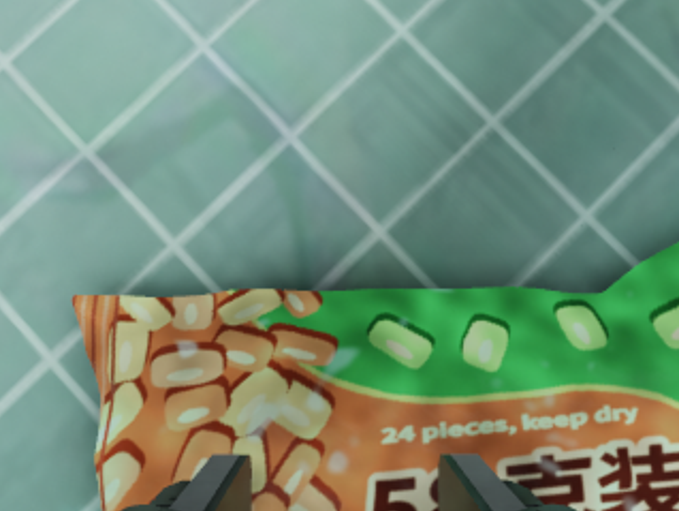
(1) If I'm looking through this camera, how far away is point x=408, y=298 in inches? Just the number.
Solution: 7.6
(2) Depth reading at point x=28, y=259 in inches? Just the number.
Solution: 8.2
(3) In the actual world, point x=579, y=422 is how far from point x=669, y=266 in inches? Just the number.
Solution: 2.1
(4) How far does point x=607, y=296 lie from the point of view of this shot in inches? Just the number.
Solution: 7.7
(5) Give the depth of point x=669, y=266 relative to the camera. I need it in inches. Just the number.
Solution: 7.7
